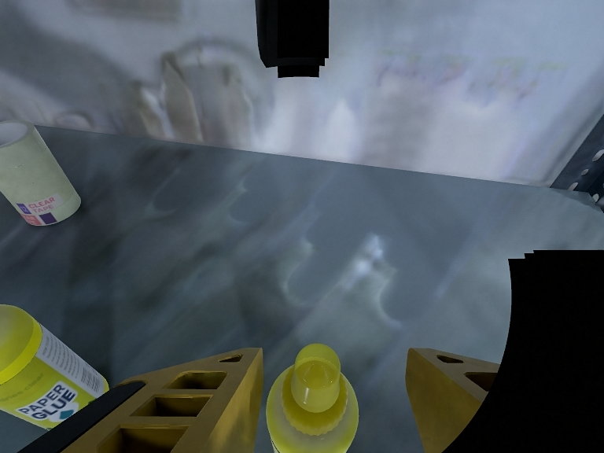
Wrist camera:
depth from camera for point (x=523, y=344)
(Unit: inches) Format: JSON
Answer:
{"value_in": 0.6}
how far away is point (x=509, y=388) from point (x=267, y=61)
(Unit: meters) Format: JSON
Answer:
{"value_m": 0.019}
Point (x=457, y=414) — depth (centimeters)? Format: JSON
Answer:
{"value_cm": 6.7}
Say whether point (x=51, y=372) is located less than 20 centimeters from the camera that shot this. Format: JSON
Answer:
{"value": true}
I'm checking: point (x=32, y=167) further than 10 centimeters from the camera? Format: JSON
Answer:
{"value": true}
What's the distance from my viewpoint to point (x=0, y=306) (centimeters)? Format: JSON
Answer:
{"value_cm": 13.2}
